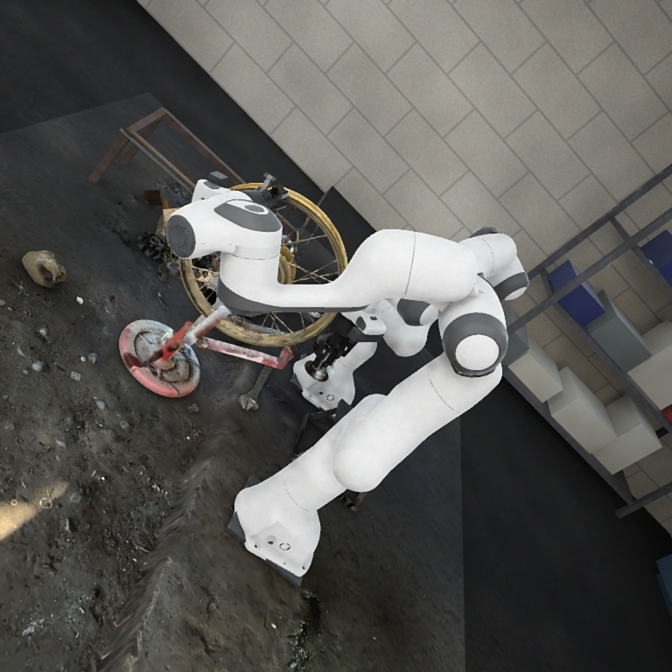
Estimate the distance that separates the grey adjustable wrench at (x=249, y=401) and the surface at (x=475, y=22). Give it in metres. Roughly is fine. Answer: 2.1 m or so.
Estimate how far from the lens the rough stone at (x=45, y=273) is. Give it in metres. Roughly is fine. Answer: The rough stone at (x=45, y=273) sits about 1.4 m away.
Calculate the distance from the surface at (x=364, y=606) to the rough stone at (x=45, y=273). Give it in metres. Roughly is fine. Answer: Around 1.0 m.
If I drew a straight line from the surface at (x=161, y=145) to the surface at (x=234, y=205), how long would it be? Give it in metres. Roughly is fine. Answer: Approximately 1.4 m.
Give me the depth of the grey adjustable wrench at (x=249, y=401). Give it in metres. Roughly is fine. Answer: The depth is 1.6 m.
